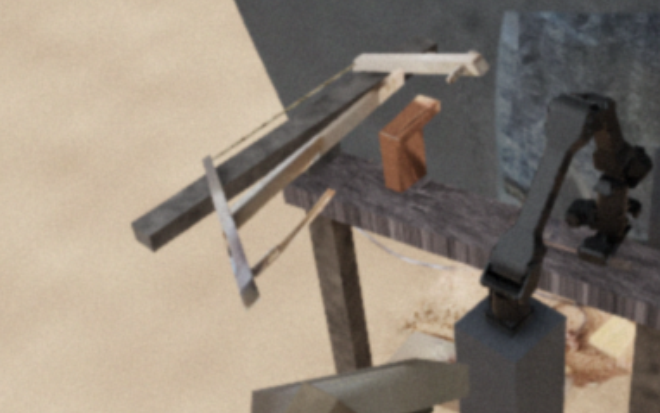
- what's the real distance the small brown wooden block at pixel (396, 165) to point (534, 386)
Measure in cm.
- That's roughly 64 cm.
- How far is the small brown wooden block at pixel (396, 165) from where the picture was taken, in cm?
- Approximately 244 cm.
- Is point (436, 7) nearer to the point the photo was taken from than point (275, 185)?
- nope
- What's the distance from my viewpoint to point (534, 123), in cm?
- About 300 cm.
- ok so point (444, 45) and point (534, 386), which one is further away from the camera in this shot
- Point (444, 45) is further away.
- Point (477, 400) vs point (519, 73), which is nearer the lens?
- Point (477, 400), it seems.
